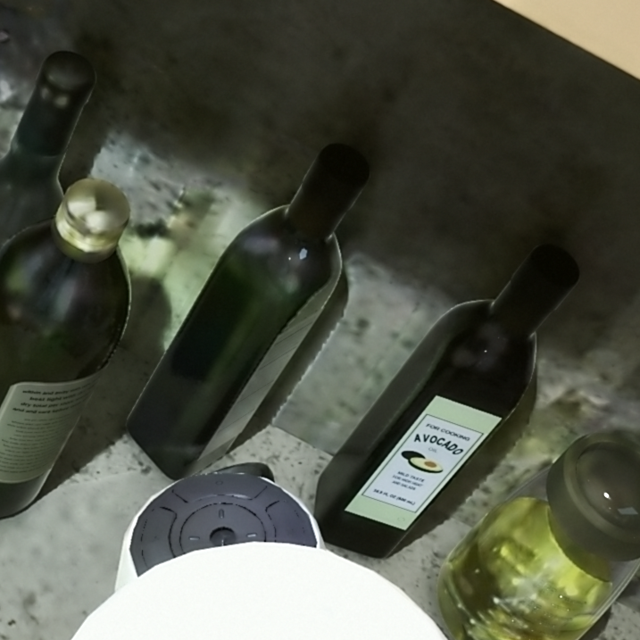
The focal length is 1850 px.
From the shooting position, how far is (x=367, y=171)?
3.207 feet

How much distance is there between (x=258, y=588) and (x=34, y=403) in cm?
63.3

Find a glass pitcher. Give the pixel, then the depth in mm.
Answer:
(627, 493), 1047 mm

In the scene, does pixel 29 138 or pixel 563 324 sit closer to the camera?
pixel 29 138

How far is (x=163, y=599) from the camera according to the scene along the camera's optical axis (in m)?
0.37

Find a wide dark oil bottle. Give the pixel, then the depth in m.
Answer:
(50, 369), 0.960 m

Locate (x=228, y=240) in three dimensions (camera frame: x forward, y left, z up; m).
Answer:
(1.104, 0.055, 0.047)

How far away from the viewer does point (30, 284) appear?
3.070ft

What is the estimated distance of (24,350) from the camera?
37.44 inches

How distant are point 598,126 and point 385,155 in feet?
0.40

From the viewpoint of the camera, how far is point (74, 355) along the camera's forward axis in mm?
956

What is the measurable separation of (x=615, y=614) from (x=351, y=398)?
9.29 inches

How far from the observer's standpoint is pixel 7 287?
0.94 meters

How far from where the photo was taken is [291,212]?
3.276ft

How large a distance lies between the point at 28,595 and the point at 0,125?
27.6 cm

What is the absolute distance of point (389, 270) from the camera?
1085mm

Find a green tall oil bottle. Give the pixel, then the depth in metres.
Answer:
(262,263), 1.009 metres

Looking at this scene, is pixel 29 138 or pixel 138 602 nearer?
pixel 138 602

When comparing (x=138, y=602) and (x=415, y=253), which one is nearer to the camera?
(x=138, y=602)

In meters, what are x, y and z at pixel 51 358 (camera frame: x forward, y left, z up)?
(0.953, 0.139, -0.020)
